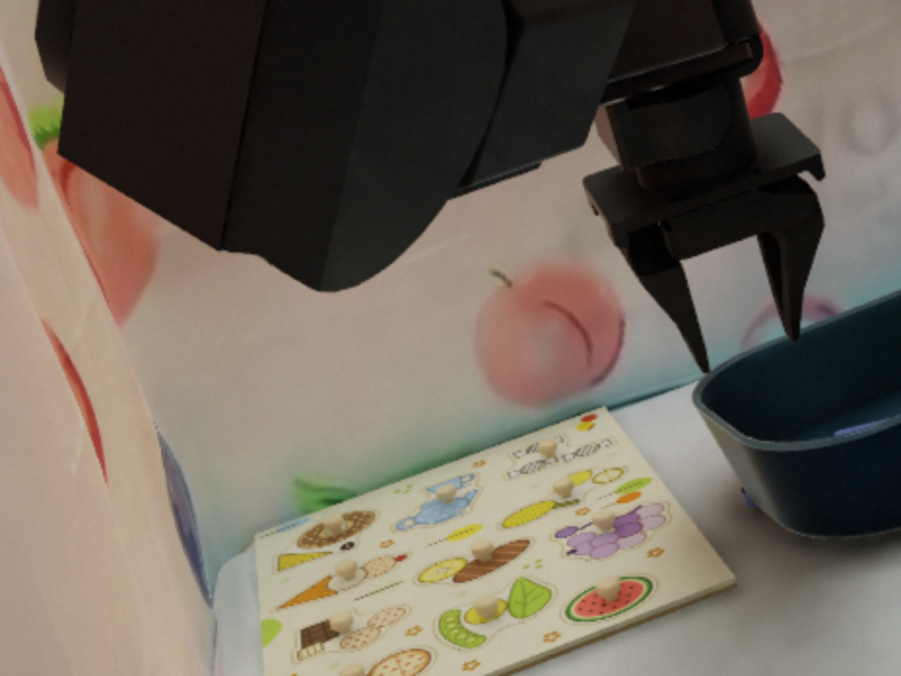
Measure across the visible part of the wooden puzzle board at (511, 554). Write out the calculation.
Physical size ≈ 22.0 cm
Opposite edges: (262, 652), (669, 493)
Apparent size = √((669 - 262)² + (652 - 493)²) = 437 px
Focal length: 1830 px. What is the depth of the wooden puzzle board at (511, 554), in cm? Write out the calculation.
Depth = focal length × physical size / apparent size = 1830 × 22.0 / 437 = 92.1 cm
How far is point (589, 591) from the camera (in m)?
0.87
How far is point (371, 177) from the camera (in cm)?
51.5
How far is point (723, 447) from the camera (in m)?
0.90
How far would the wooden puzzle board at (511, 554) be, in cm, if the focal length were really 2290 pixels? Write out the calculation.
Depth = focal length × physical size / apparent size = 2290 × 22.0 / 437 = 115.3 cm
